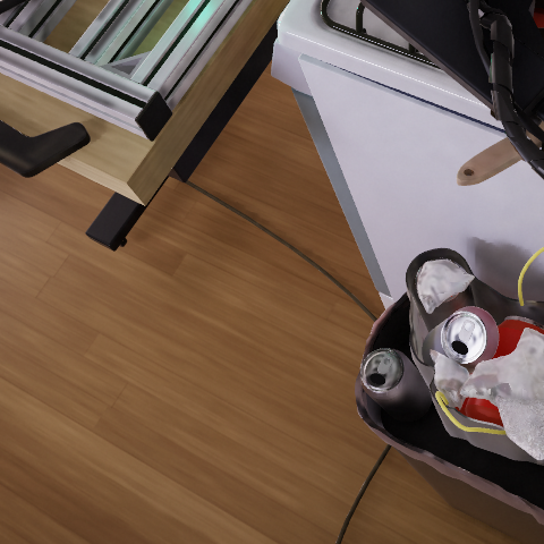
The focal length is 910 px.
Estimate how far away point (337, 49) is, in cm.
86.7
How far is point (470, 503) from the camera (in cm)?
136.4
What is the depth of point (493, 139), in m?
0.840
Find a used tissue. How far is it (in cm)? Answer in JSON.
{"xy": [512, 387], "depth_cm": 89.5}
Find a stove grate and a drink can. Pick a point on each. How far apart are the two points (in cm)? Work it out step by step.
Stove grate: pixel (363, 35), depth ≈ 86.3 cm
Drink can: pixel (389, 368), depth ≈ 109.3 cm
Offset across the image ≈ 34.1 cm
Depth offset = 109.3 - 86.3 = 23.0 cm
Distance = sqrt(offset across the image^2 + depth offset^2) = sqrt(34.1^2 + 23.0^2) = 41.1 cm
